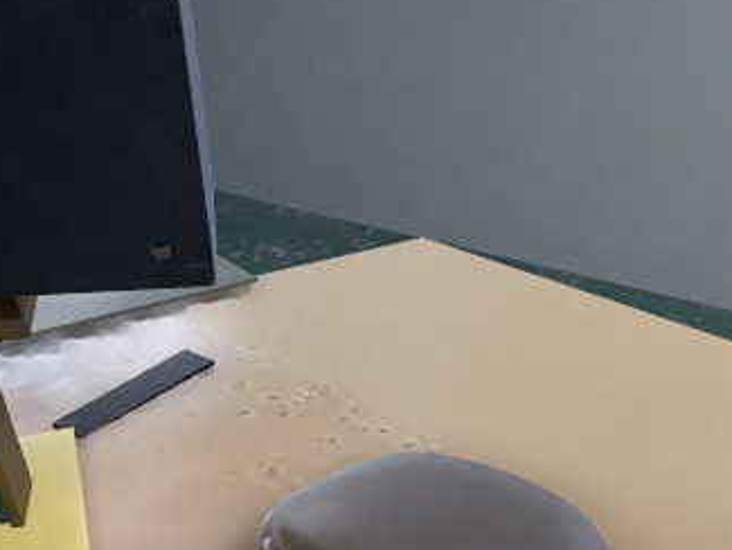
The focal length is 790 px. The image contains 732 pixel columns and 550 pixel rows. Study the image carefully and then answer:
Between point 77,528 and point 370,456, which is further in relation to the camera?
point 370,456

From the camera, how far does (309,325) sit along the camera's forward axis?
0.469 m

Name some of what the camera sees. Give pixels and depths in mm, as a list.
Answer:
- black strip (156, 386): 394 mm

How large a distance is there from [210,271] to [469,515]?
124 mm

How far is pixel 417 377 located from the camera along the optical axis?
0.401 metres

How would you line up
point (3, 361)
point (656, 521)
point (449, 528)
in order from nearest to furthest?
point (449, 528)
point (656, 521)
point (3, 361)

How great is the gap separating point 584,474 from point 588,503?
2.1cm

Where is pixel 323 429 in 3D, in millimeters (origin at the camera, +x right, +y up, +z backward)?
(-18, -69, -354)

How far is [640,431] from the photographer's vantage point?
340mm

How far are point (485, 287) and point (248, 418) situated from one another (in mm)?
215

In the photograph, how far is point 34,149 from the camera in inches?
6.45

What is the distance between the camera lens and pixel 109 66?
15.5cm

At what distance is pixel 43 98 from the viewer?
158 millimetres

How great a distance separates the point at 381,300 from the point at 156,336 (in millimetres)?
133

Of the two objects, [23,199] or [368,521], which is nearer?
[23,199]

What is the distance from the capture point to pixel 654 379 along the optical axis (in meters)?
0.389

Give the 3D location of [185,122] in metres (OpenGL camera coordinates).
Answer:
(-0.033, 0.028, -0.164)

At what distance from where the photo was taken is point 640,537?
0.881 feet
